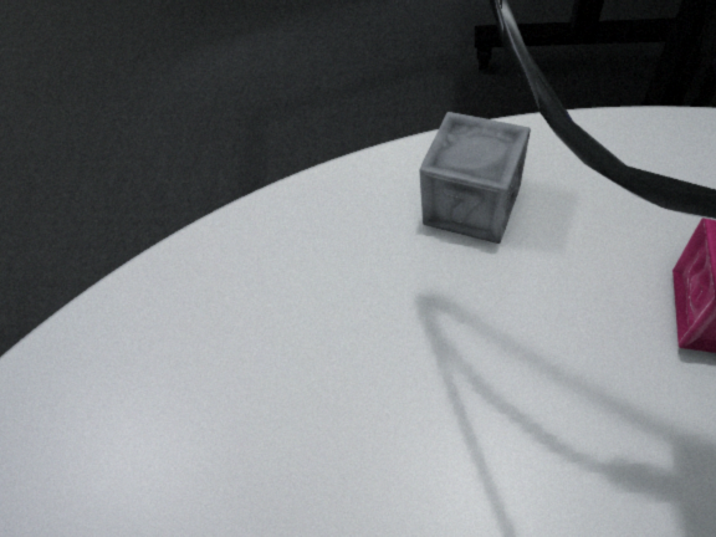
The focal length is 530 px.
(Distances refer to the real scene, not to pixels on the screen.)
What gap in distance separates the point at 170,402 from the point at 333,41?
5.416ft

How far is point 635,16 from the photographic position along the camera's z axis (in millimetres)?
1603

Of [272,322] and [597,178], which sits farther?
[597,178]

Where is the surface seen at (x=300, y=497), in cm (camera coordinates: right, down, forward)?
(-3.0, 11.9, 27.8)

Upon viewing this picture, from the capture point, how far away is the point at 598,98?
143.8 centimetres

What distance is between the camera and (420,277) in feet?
1.121

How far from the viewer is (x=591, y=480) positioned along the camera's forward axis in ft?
0.862

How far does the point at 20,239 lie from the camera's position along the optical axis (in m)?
1.463

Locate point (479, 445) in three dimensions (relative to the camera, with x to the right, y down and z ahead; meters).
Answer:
(0.064, 0.093, 0.280)

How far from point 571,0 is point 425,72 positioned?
0.557 meters

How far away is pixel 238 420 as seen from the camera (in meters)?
0.305

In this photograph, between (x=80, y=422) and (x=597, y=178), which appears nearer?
(x=80, y=422)

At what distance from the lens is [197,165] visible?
4.990 feet

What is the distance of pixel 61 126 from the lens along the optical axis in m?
1.709

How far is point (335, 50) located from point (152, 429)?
1.622m

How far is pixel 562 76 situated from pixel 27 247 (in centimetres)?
153.7
